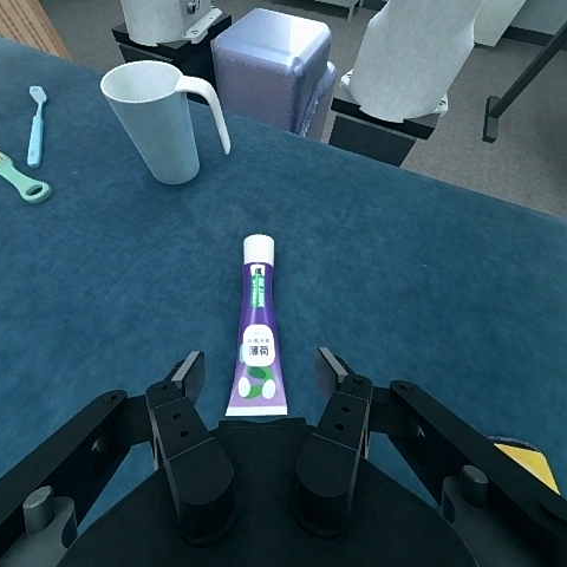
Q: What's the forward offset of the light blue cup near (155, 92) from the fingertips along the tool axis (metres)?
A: 0.150
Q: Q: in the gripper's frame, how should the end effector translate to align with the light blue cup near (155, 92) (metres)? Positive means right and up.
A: (-0.122, 0.267)
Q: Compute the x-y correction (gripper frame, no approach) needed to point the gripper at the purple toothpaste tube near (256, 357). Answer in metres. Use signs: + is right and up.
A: (-0.002, -0.016)
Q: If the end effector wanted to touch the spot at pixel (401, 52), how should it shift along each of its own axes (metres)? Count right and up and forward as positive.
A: (0.196, 0.350, 0.184)
